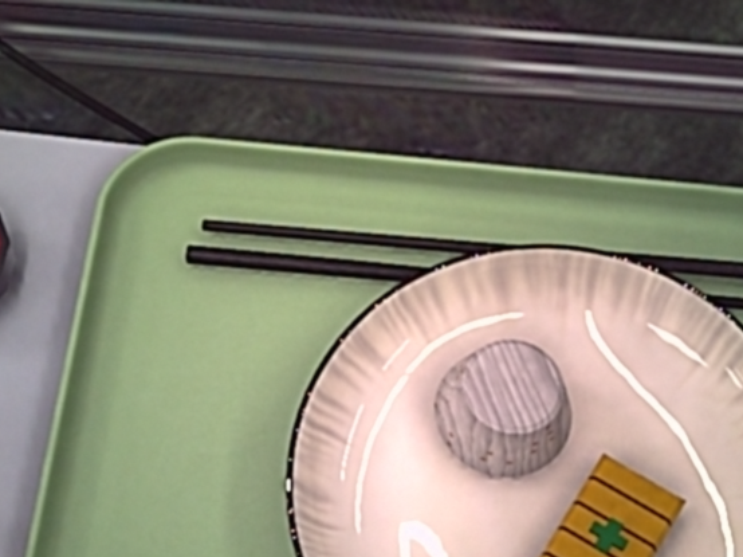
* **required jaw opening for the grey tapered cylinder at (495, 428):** 47 mm.
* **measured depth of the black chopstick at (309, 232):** 555 mm.
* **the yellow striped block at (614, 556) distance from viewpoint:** 483 mm.
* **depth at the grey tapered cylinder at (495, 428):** 491 mm.
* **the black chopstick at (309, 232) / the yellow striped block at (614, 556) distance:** 168 mm.
